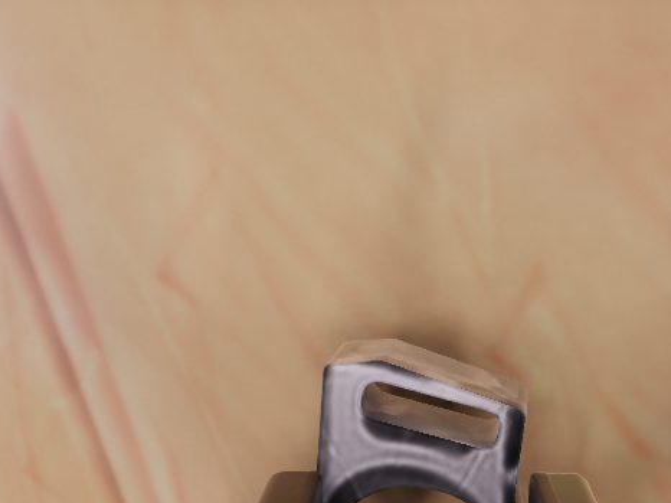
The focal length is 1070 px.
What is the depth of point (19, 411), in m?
0.158
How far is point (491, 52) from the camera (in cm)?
15.2
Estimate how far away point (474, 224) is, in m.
0.155
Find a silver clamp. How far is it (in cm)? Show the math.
Location: (363, 434)
Edge pixels: (319, 429), (522, 438)
Size in pixels = √((522 − 319)² + (438 − 429)²) = 203 px
Real size ≈ 2.5 cm
Distance from the camera = focal length × real size ÷ size in pixels = 1070 × 2.5 ÷ 203 = 13.2 cm
